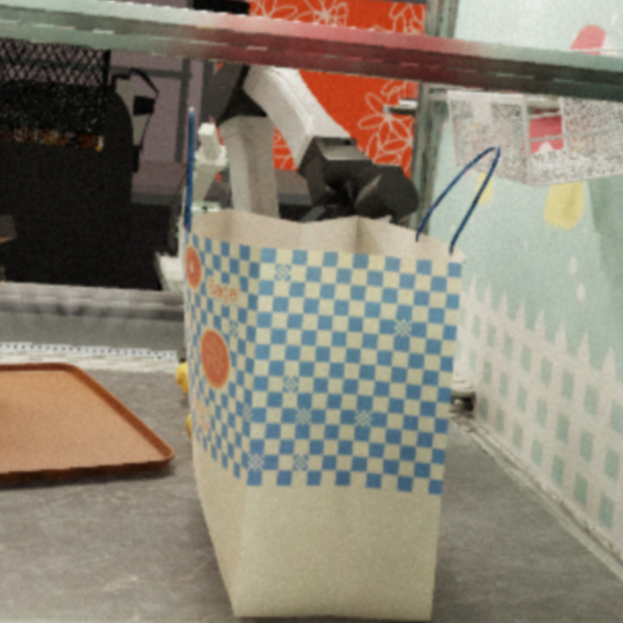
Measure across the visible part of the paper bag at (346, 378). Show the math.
Actual span ≈ 20.8 cm
Edge pixels: (186, 359), (450, 391)
Span in pixels = √((450 − 186)² + (391 − 359)²) = 266 px
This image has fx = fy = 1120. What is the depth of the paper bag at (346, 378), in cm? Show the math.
Distance from the camera = focal length × actual span ÷ span in pixels = 1120 × 20.8 ÷ 266 = 87.6 cm
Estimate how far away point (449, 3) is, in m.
1.771
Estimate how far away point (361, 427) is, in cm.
81.9
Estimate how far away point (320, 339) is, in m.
0.807
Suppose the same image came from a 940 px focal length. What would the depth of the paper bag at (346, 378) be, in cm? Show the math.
Distance from the camera = focal length × actual span ÷ span in pixels = 940 × 20.8 ÷ 266 = 73.5 cm
